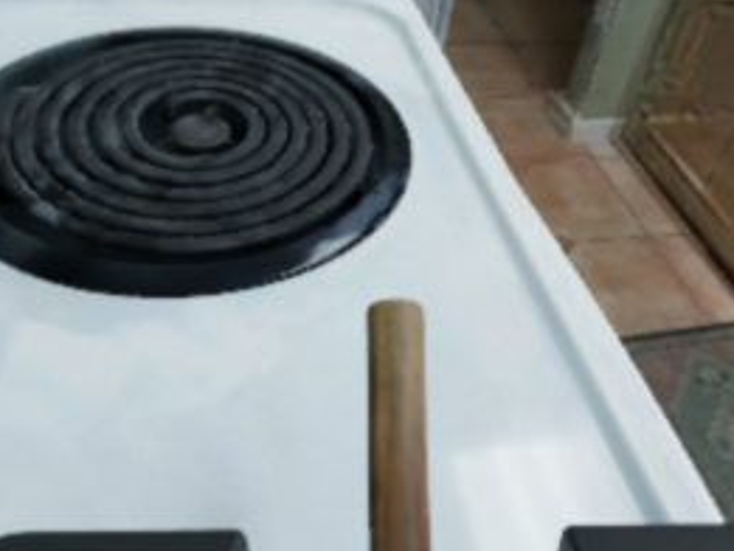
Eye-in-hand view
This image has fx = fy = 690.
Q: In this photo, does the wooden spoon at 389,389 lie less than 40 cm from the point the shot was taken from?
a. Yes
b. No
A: a.
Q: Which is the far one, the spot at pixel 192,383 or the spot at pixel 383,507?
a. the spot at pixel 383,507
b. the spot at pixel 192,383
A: b.
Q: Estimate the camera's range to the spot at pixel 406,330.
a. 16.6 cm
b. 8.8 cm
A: a.
